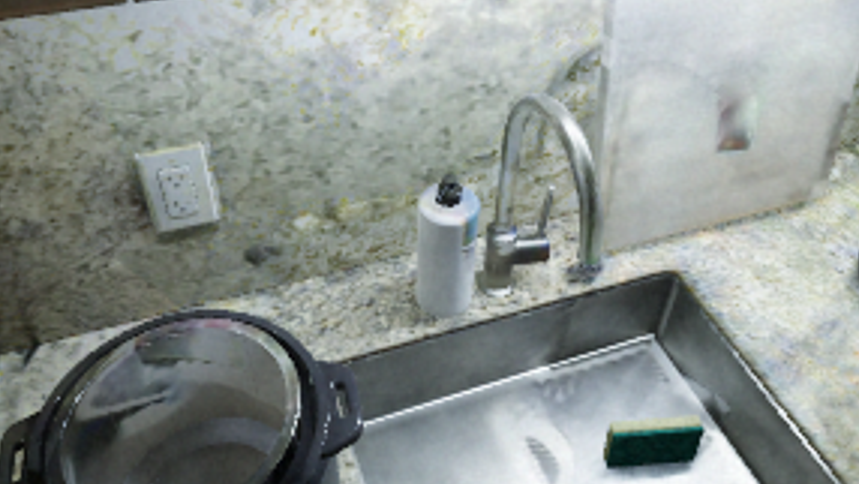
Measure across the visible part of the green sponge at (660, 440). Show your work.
Physical size ~ 12.6 cm
Edges: (603, 445), (702, 437)
Size in the image = sqrt((702 - 603)**2 + (445 - 437)**2) = 99 px
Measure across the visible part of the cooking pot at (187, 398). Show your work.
Physical size ~ 20.2 cm
Edges: (48, 434), (296, 434)
Size in the image = 296 - 48 = 248 px
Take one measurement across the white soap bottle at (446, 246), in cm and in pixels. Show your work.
Physical size ~ 7.1 cm
Edges: (417, 246), (476, 246)
Size in the image = 476 - 417 = 59 px
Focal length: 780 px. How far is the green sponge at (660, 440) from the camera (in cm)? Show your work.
Depth = focal length * physical size / size in the image = 780 * 12.6 / 99 = 99.3 cm
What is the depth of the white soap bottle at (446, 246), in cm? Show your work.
Depth = focal length * physical size / size in the image = 780 * 7.1 / 59 = 93.9 cm
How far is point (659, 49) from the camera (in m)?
0.965
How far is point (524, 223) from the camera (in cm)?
114.9
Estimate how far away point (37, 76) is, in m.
0.748
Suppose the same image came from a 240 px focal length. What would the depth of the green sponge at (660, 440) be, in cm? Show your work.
Depth = focal length * physical size / size in the image = 240 * 12.6 / 99 = 30.5 cm
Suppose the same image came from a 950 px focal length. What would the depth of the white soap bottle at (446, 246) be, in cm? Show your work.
Depth = focal length * physical size / size in the image = 950 * 7.1 / 59 = 114.3 cm
